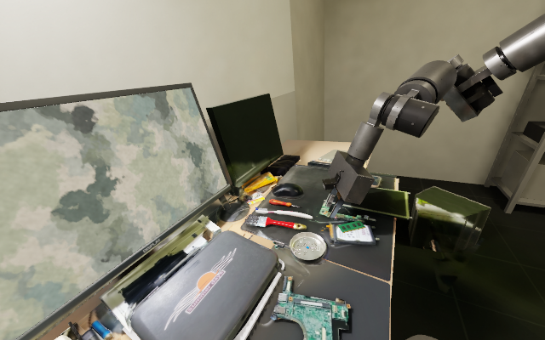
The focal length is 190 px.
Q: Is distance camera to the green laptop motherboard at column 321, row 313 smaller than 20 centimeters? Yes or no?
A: no
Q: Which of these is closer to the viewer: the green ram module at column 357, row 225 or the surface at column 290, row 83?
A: the green ram module at column 357, row 225
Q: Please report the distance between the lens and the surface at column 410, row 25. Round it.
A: 160 centimeters
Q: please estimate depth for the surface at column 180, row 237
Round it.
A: 53 centimeters
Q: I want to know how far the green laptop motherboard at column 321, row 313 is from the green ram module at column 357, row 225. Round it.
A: 26 centimeters
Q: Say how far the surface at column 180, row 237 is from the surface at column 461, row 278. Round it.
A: 153 centimeters
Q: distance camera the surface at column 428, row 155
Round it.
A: 194 centimeters
